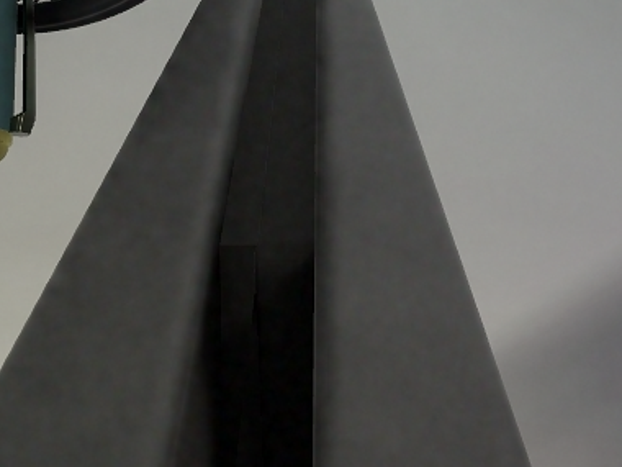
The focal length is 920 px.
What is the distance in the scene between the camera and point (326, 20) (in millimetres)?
73

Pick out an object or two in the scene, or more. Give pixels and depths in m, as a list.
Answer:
- black mesh pen cup (79,9): 0.150 m

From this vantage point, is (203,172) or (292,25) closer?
(203,172)

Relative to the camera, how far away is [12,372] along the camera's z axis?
0.036m

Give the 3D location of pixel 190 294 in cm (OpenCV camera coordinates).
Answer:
(-0.5, 0.3, 4.1)

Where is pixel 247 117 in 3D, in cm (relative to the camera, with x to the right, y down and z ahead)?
(-0.4, -0.7, 5.9)

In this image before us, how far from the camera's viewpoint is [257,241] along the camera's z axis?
46mm

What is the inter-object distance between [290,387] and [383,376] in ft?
0.048

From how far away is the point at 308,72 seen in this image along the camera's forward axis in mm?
66

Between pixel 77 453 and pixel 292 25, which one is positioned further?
pixel 292 25

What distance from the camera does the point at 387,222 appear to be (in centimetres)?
4.6

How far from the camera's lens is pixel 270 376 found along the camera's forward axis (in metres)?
0.049

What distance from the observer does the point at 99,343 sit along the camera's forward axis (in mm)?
38

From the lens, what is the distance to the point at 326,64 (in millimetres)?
65

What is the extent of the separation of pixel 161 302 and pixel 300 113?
2.3cm

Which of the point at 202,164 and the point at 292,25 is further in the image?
the point at 292,25
